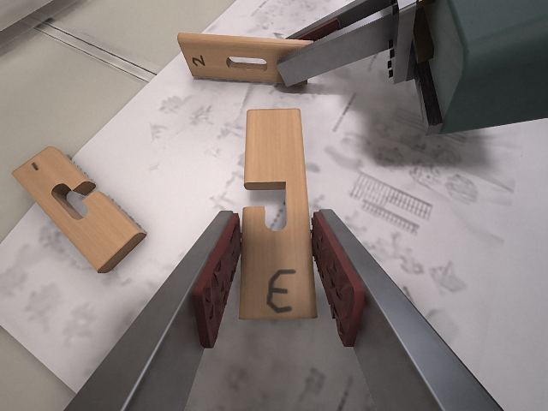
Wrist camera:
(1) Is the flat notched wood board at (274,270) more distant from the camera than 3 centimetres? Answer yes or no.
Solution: Yes.
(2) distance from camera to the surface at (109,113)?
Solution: I'd say 14.6 centimetres.
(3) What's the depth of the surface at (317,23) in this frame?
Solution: The depth is 12.2 centimetres.
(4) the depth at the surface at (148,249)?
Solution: Close to 10.9 centimetres.
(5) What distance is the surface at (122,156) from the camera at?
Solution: 13.0 centimetres, roughly.
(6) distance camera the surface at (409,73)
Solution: The camera is 10.5 centimetres from the surface at (409,73).
